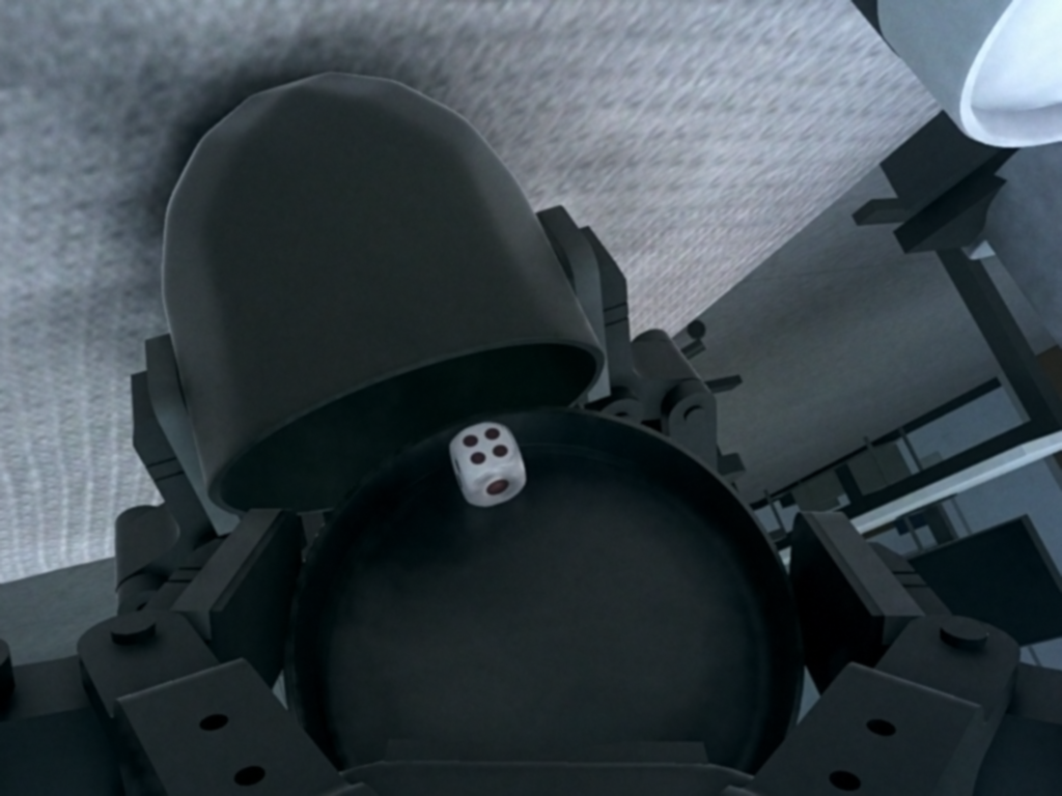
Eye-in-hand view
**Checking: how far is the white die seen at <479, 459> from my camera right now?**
16 centimetres

